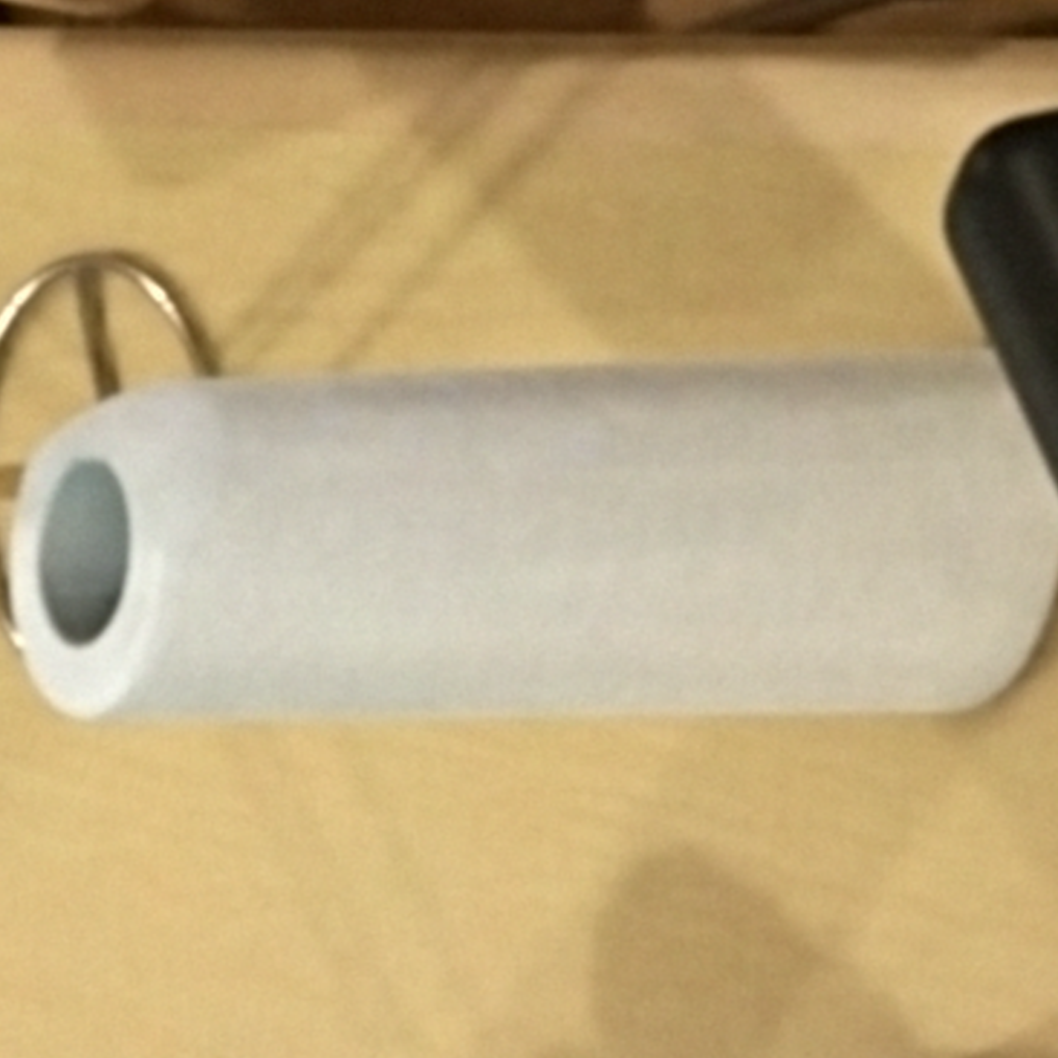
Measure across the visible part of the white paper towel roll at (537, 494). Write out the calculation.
Actual span ≈ 8.4 cm
Endpoints: (532, 367), (546, 714)
Span in the image = √((546 − 532)² + (714 − 367)²) = 347 px
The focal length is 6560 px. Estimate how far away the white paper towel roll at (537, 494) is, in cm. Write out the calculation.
Distance from the camera = focal length × actual span / span in the image = 6560 × 8.4 / 347 = 158.8 cm
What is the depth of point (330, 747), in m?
1.885
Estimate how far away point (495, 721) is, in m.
1.826
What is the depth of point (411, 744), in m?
1.856
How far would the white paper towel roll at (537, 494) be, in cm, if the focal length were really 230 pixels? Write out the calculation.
Distance from the camera = focal length × actual span / span in the image = 230 × 8.4 / 347 = 5.6 cm
